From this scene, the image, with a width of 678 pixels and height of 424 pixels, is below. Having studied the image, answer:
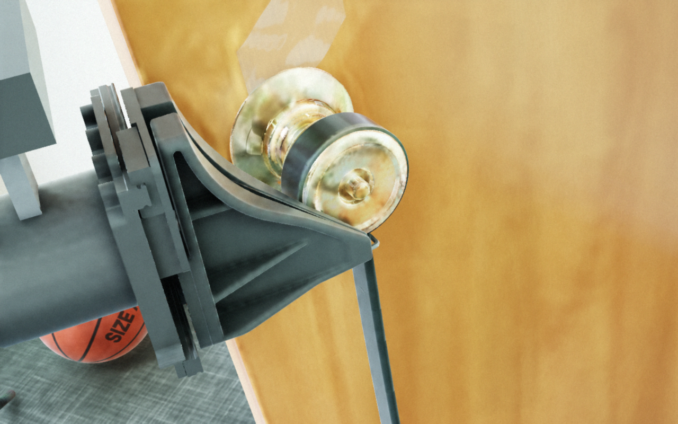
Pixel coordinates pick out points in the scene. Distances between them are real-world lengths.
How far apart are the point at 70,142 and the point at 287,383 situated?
1.322 metres

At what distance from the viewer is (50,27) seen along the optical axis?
5.086 feet

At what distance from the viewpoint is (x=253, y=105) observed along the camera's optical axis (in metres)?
0.423

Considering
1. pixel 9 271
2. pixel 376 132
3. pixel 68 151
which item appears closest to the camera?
pixel 9 271

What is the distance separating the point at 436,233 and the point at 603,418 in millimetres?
289

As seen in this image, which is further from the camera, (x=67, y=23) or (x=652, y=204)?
(x=67, y=23)

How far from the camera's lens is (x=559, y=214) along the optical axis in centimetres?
57.5

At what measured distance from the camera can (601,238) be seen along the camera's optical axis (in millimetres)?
609

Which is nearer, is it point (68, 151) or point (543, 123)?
point (543, 123)

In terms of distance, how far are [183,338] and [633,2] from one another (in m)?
0.330

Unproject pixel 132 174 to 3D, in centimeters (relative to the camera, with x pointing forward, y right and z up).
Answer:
(30.5, -7.0, 1.3)

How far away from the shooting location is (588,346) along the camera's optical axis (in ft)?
2.167

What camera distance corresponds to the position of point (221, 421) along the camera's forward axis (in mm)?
1536

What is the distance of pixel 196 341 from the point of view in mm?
1707

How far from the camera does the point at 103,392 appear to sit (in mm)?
1645

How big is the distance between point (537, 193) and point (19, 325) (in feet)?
1.086

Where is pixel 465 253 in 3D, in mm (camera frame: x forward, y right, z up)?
(547, 76, -25)

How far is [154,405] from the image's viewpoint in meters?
1.596

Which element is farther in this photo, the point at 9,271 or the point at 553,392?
the point at 553,392

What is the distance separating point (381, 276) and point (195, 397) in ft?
3.752

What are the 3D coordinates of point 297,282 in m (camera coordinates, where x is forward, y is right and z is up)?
(0.394, -0.018, -0.031)

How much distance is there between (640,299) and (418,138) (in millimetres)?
274

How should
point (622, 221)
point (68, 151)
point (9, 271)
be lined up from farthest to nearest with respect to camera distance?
point (68, 151), point (622, 221), point (9, 271)
